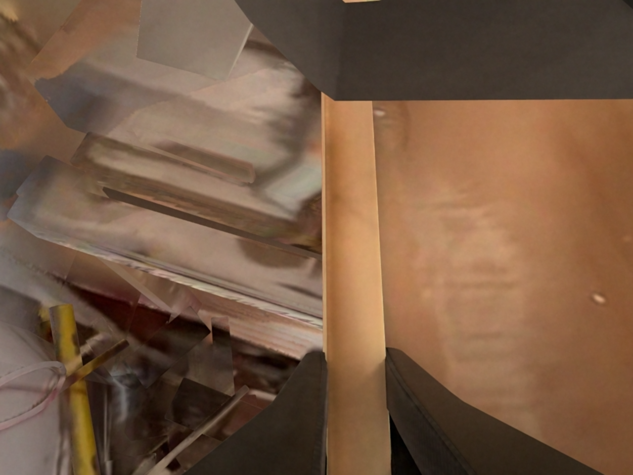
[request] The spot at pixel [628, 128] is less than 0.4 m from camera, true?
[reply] Yes
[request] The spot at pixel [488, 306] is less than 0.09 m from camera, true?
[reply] No
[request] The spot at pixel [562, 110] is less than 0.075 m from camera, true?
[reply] No
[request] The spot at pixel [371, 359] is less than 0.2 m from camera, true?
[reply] Yes
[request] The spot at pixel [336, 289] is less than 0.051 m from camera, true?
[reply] No
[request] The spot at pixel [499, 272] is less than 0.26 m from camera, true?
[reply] Yes
